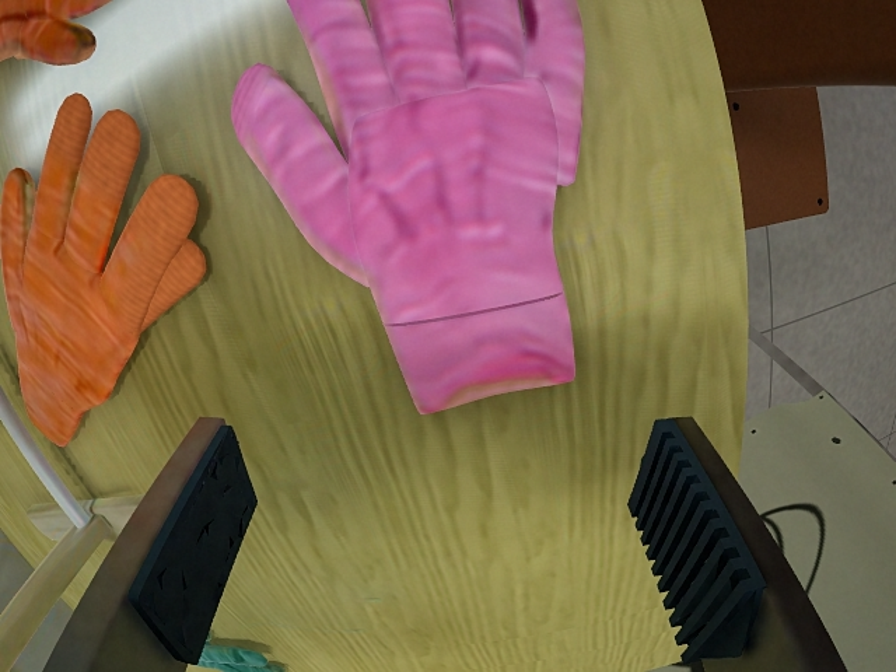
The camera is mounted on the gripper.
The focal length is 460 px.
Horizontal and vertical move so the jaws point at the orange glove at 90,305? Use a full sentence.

Before approaching the orange glove at 90,305, the arm must first move 15 cm to the left and 0 cm up.

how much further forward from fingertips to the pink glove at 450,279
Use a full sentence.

The along-axis distance from the fingertips to the pink glove at 450,279 works out to 7 cm.

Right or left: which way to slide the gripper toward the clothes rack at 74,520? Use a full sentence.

Relative to my fingers, the clothes rack at 74,520 is on my left.

